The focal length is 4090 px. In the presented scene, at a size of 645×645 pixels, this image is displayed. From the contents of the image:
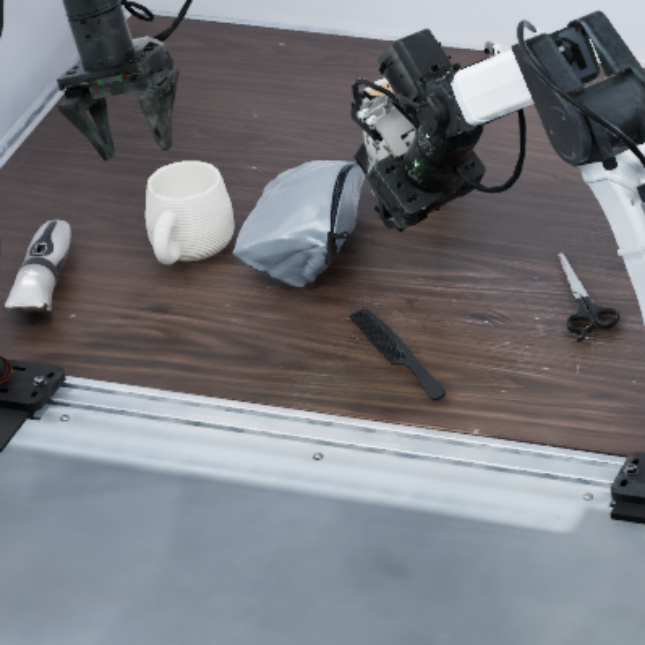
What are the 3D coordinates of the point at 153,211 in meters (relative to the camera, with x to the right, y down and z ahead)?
(-0.175, -0.115, 4.233)

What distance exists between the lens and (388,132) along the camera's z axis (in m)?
4.082

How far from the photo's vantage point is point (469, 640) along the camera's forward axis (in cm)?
366.7

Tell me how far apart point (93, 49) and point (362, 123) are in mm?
289

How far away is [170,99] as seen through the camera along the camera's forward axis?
4208 mm

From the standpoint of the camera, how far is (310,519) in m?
3.847

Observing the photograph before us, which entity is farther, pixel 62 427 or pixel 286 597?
pixel 62 427

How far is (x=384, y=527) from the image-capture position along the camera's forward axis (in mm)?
3823

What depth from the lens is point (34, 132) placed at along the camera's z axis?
4.515 metres

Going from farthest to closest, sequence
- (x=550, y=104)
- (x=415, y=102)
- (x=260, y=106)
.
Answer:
(x=260, y=106) > (x=415, y=102) > (x=550, y=104)

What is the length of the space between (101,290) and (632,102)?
752mm

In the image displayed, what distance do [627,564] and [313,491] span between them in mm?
329

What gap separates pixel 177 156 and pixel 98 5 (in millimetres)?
323

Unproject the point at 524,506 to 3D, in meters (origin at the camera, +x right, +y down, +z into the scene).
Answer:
(0.189, 0.172, 3.827)

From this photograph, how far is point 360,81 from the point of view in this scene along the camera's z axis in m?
4.082

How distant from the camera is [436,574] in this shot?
375.4cm
